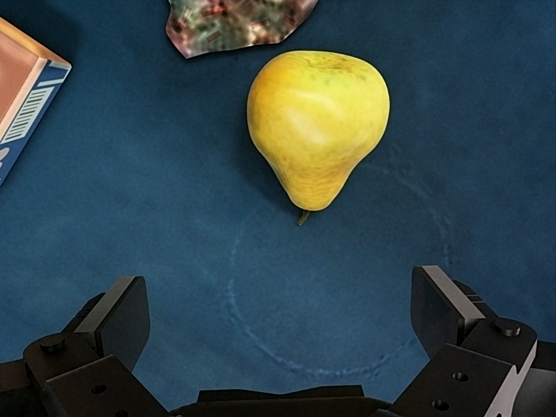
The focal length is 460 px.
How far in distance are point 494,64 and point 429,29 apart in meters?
0.05

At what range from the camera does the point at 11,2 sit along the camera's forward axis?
0.26 metres

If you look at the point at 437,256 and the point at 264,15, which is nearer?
the point at 264,15

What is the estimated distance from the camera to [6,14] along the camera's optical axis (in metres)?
0.26

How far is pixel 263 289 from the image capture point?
1.020 feet

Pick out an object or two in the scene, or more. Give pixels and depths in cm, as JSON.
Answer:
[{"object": "yellow fruit", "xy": [335, 112], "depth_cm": 21.3}]

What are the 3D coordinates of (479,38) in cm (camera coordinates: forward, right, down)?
(28.7, 12.7, -10.7)

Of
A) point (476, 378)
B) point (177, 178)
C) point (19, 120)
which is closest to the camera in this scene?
point (476, 378)

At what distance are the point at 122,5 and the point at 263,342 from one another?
23.3 centimetres

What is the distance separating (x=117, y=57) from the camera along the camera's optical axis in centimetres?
26.9

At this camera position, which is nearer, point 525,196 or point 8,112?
point 8,112

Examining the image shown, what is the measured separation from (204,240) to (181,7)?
5.56 inches

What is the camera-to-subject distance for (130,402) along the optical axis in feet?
0.24

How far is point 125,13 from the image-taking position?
0.26 metres

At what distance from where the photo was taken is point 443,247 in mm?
317

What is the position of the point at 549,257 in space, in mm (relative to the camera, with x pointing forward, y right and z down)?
(326, 194, 35)

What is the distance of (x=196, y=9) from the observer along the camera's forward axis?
25.4 centimetres

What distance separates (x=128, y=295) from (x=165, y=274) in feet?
0.58
